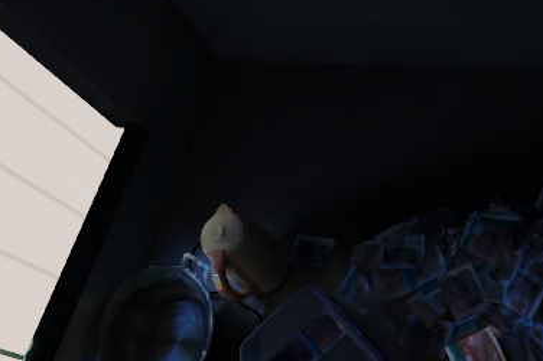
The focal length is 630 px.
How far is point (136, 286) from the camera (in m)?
1.619
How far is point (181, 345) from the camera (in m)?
1.628
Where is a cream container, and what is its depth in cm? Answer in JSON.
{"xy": [230, 234], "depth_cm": 143.4}
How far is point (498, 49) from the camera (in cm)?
156.1
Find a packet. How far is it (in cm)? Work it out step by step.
Location: (321, 250)
Opposite edges: (293, 248), (330, 253)
Apparent span = sqrt((330 - 293)**2 + (253 - 248)**2) = 37 px
Physical span ~ 10.0 cm
Distance = focal length * physical span / apparent span = 630 * 10.0 / 37 = 170.3 cm
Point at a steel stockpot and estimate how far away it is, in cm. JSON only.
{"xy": [178, 332], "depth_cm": 164.8}
